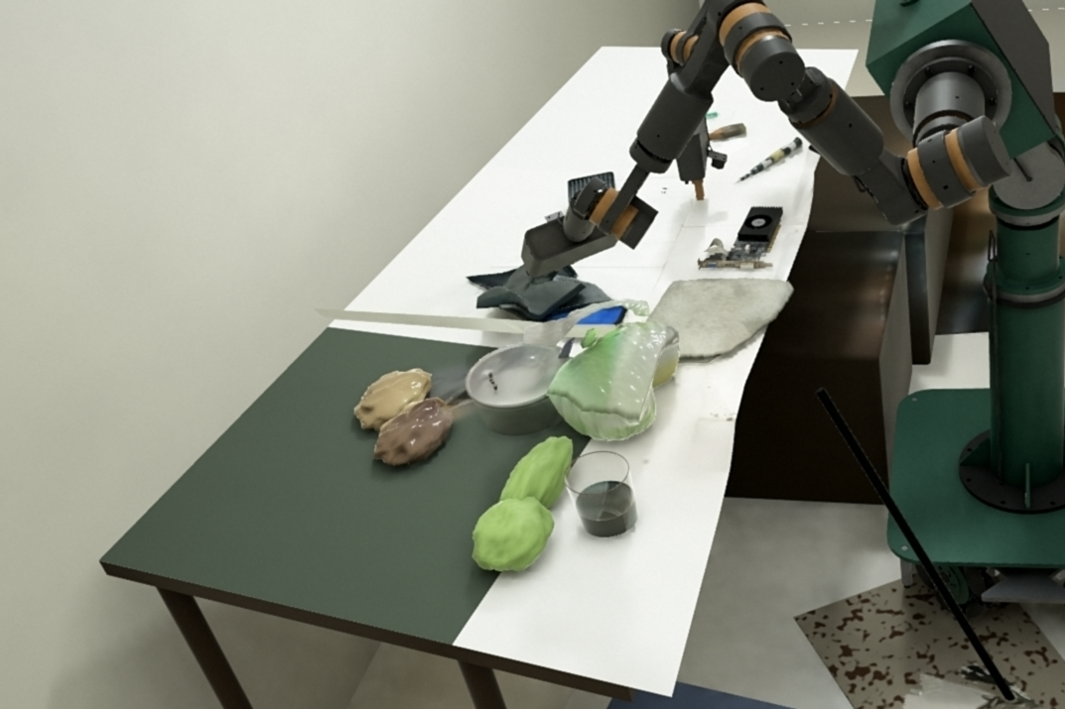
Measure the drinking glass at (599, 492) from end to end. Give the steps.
Actual size ≈ 11.4 cm
Edge pixels: (591, 452), (609, 537)
Size in pixels = sqrt((609 - 591)^2 + (537 - 452)^2) = 87 px
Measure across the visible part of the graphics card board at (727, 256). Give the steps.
Actual size ≈ 13.6 cm
Edge pixels: (697, 265), (773, 243)
Size in pixels = sqrt((773 - 697)^2 + (265 - 243)^2) = 79 px
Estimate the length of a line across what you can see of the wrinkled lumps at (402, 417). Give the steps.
Actual size ≈ 11.0 cm
Edge pixels: (375, 429), (442, 400)
Size in pixels = sqrt((442 - 375)^2 + (429 - 400)^2) = 73 px
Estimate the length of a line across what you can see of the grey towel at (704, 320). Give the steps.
Actual size ≈ 20.2 cm
Edge pixels: (646, 320), (773, 320)
Size in pixels = 773 - 646 = 127 px
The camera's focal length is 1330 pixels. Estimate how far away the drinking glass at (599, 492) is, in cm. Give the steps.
Distance = focal length * actual size / size in pixels = 1330 * 11.4 / 87 = 174.3 cm
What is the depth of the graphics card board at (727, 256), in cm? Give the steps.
Distance = focal length * actual size / size in pixels = 1330 * 13.6 / 79 = 229.0 cm
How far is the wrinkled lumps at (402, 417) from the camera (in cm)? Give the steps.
Distance = focal length * actual size / size in pixels = 1330 * 11.0 / 73 = 200.4 cm
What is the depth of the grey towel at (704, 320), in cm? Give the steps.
Distance = focal length * actual size / size in pixels = 1330 * 20.2 / 127 = 211.5 cm
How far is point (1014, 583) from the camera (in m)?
2.40
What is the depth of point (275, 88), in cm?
236.4
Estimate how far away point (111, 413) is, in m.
1.98
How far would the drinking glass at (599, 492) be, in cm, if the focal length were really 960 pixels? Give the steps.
Distance = focal length * actual size / size in pixels = 960 * 11.4 / 87 = 125.8 cm
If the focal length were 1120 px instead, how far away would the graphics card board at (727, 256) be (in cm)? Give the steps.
Distance = focal length * actual size / size in pixels = 1120 * 13.6 / 79 = 192.8 cm
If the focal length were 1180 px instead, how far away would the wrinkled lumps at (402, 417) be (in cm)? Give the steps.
Distance = focal length * actual size / size in pixels = 1180 * 11.0 / 73 = 177.8 cm
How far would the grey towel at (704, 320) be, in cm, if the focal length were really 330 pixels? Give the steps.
Distance = focal length * actual size / size in pixels = 330 * 20.2 / 127 = 52.5 cm
